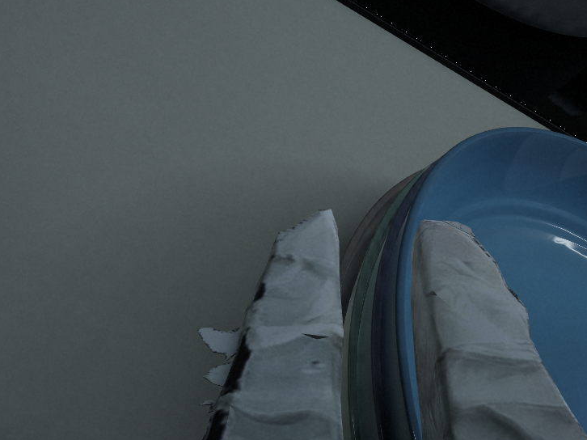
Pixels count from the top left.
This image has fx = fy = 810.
(1) Measure the sideways offset of the spot at pixel 535,335 from the jaws. Use cm. Format: JSON Use signs: + is left.
Solution: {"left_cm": -5.0}
(2) From the tips of the fingers, how far forward along the approach axis is the spot at pixel 535,335 in cm? Format: JSON
Solution: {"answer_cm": 5.5}
